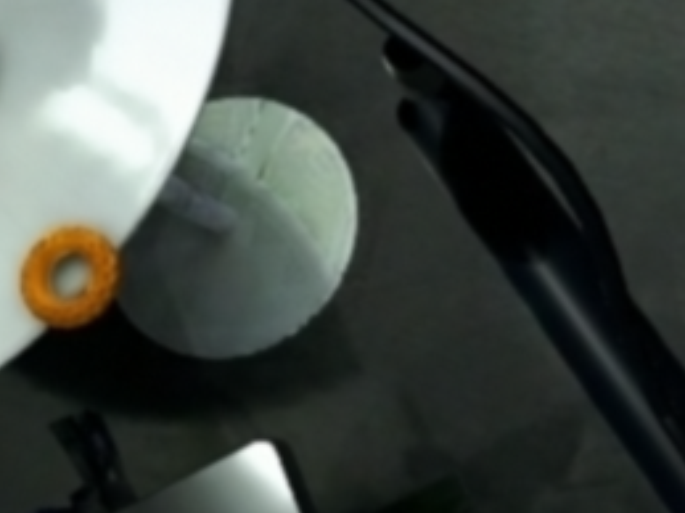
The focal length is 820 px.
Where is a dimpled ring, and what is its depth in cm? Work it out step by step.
Position in the image: (43, 252)
Edge pixels: (70, 228), (70, 327)
Span in pixels = 327 - 228 = 99 px
Physical span ≈ 8.5 cm
Distance from the camera = focal length × physical span / span in pixels = 820 × 8.5 / 99 = 70.4 cm
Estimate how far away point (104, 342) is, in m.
1.848
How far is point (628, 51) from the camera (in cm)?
180.3
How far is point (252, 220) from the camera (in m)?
1.844
